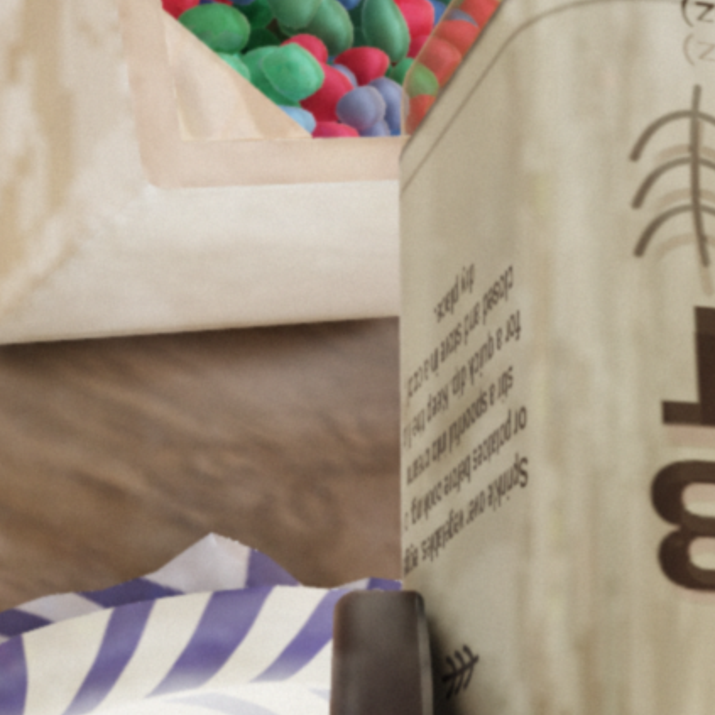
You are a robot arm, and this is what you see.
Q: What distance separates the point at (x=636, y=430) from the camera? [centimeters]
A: 13.5 cm
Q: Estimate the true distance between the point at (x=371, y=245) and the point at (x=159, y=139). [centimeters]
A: 4.2 cm
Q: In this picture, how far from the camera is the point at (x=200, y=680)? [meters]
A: 0.217 m
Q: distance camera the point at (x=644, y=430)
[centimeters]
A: 13.5 cm
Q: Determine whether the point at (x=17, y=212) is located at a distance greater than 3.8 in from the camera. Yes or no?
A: yes
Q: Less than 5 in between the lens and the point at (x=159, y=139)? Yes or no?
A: no
